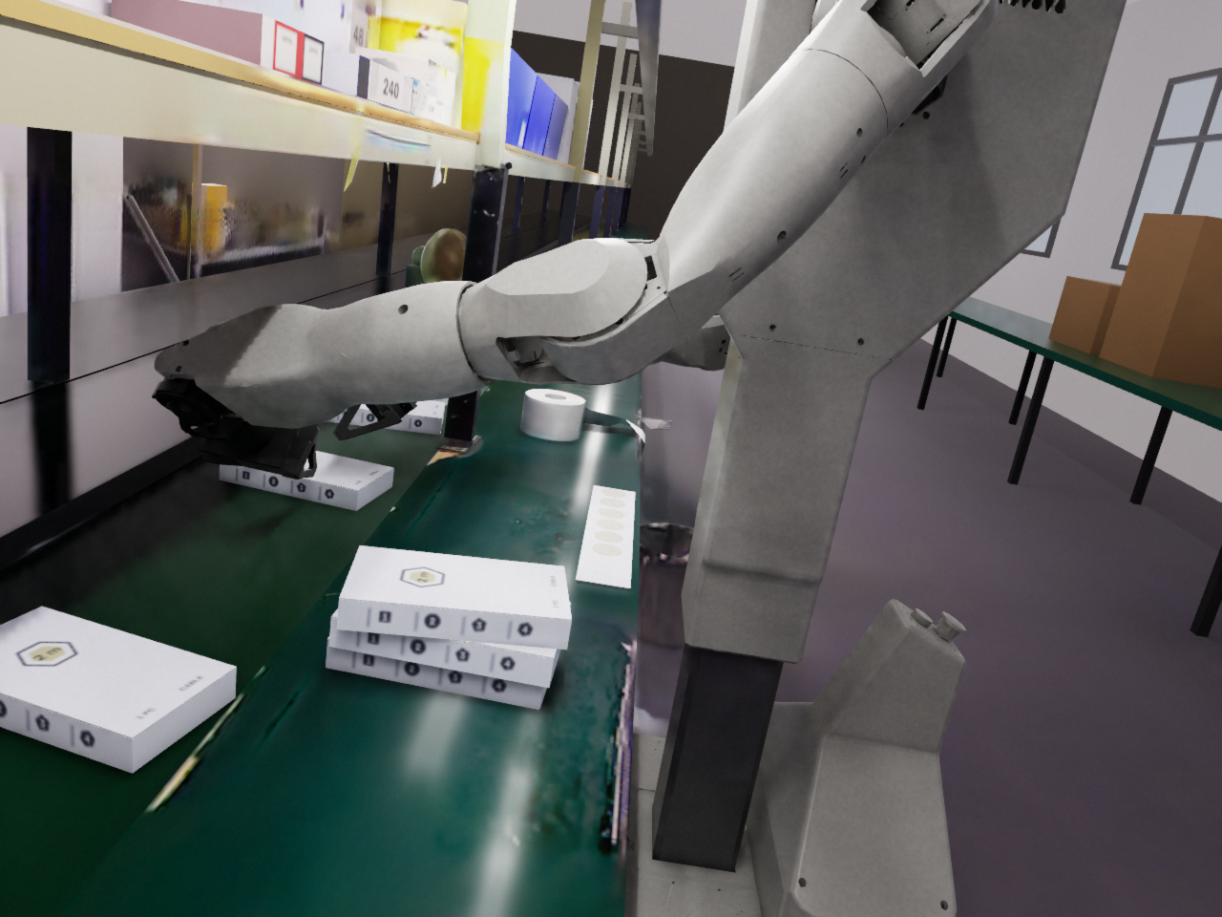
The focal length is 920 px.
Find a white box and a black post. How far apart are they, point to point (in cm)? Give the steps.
White box: pixel (511, 593), depth ~ 79.9 cm
Black post: pixel (481, 231), depth ~ 136.8 cm
Gap across the image ~ 46.8 cm
Depth gap = 136.8 - 79.9 = 56.9 cm
Total distance = sqrt(gap across the image**2 + depth gap**2) = sqrt(46.8**2 + 56.9**2) = 73.7 cm
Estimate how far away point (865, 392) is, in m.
1.09
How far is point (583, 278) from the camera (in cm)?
74.0
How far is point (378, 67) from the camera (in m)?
0.87
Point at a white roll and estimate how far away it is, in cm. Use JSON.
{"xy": [549, 415], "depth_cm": 157.4}
